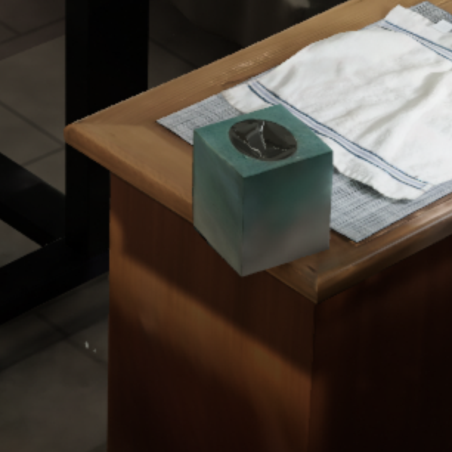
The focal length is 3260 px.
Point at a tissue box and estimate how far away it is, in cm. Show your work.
Location: (268, 149)
Edges: (241, 115), (285, 262)
Span in pixels = sqrt((285 - 241)**2 + (262 - 115)**2) = 153 px
Real span ~ 16.6 cm
Depth = focal length * real span / span in pixels = 3260 * 16.6 / 153 = 353.7 cm
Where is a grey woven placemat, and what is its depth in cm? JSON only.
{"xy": [355, 209], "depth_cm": 360.6}
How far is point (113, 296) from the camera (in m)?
3.846
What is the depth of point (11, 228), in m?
4.656
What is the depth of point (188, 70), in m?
5.062
